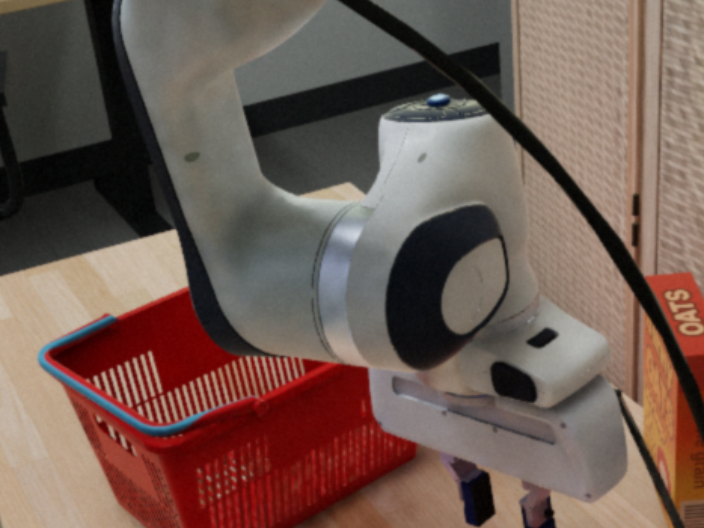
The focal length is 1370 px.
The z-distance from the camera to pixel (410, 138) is 79.7cm.
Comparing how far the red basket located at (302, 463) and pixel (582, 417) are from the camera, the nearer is pixel (582, 417).
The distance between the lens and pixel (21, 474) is 121.8cm.
